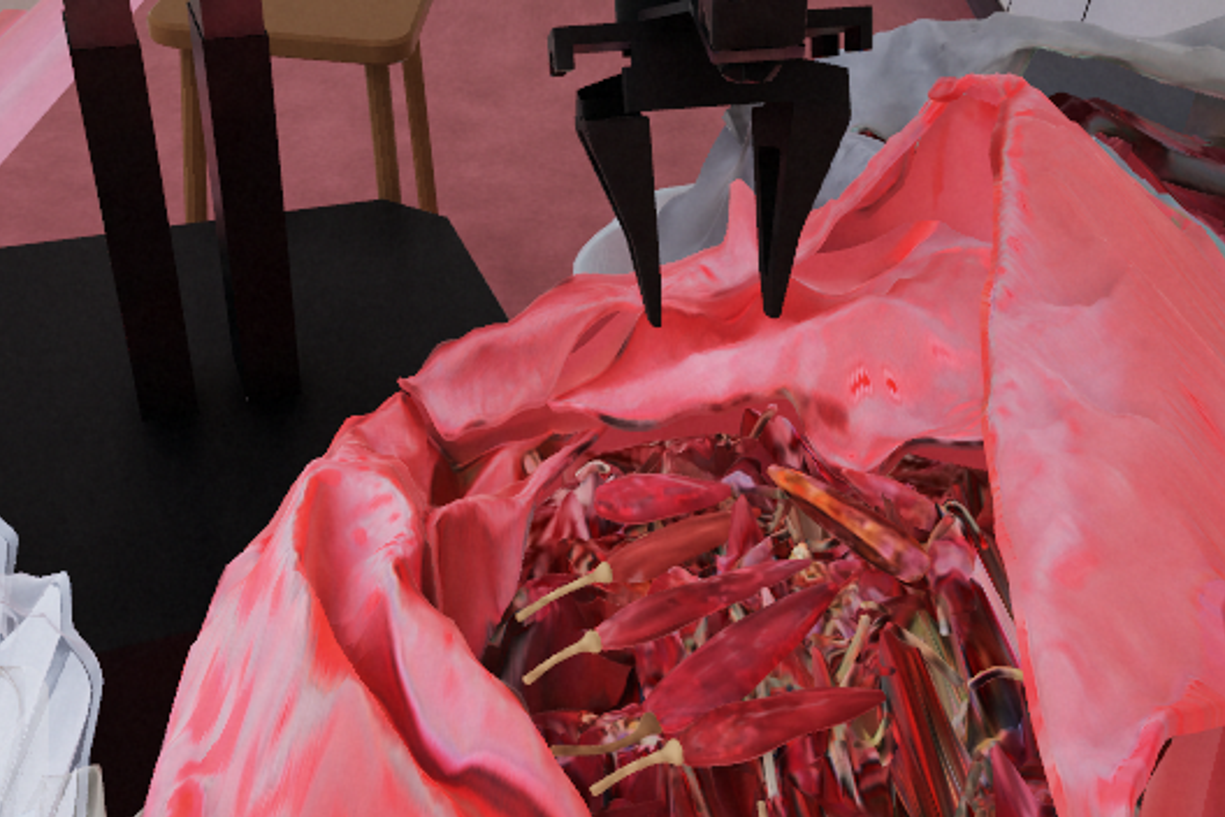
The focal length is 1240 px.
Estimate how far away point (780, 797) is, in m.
0.486
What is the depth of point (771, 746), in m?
0.481
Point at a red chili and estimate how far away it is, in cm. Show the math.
Location: (622, 625)
Edge pixels: (598, 635), (809, 564)
Span in pixels = √((809 − 598)² + (635 − 564)²) = 223 px
Physical span ≈ 9.9 cm
Depth = focal length × physical span ÷ span in pixels = 1240 × 9.9 ÷ 223 = 55.0 cm
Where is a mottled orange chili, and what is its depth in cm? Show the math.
Location: (861, 525)
Edge pixels: (767, 467), (926, 573)
Span in pixels = √((926 − 767)² + (573 − 467)²) = 191 px
Physical span ≈ 9.1 cm
Depth = focal length × physical span ÷ span in pixels = 1240 × 9.1 ÷ 191 = 59.1 cm
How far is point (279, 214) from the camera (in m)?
1.050
